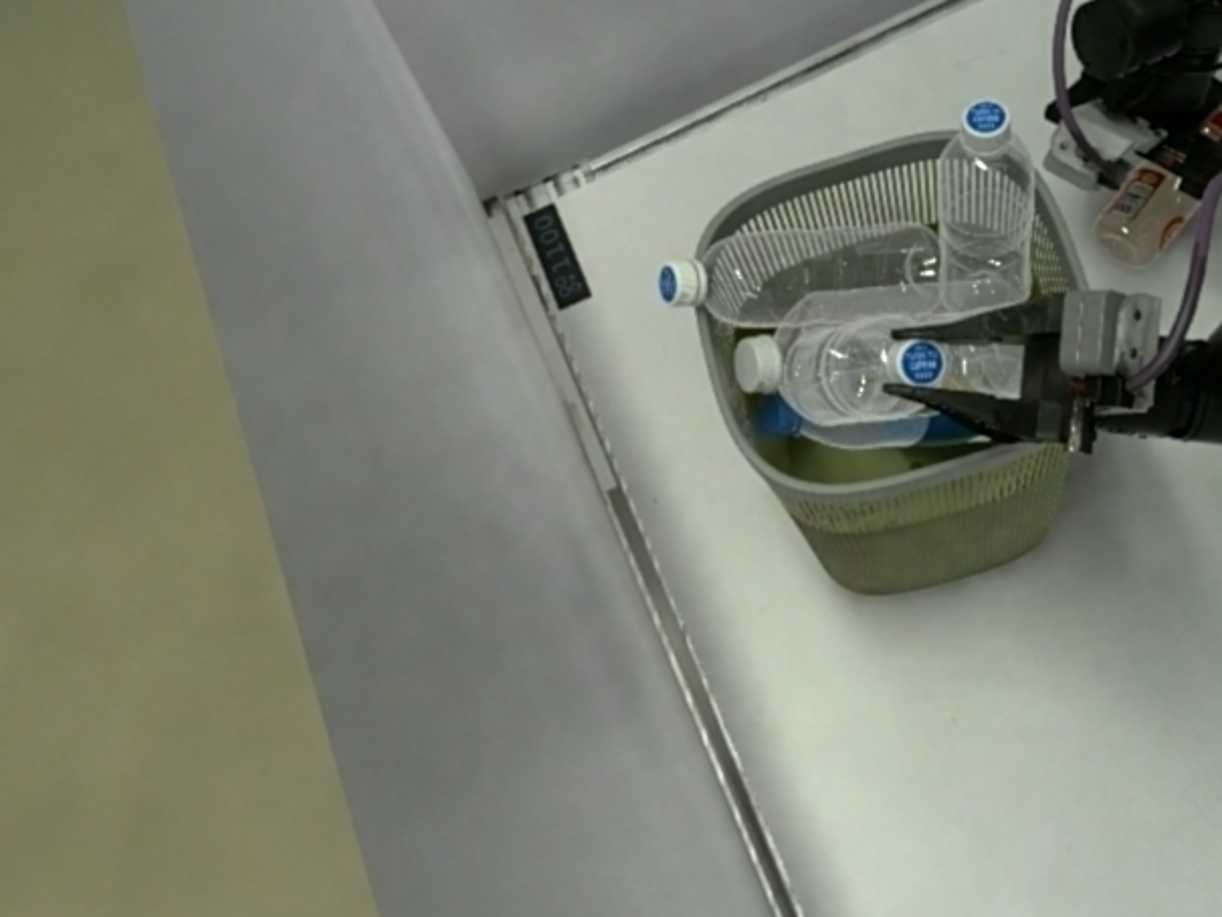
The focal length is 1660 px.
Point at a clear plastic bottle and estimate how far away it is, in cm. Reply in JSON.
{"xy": [827, 366], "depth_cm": 104.5}
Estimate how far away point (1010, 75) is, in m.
1.511
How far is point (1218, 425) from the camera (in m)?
0.904
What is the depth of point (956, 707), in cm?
129.8
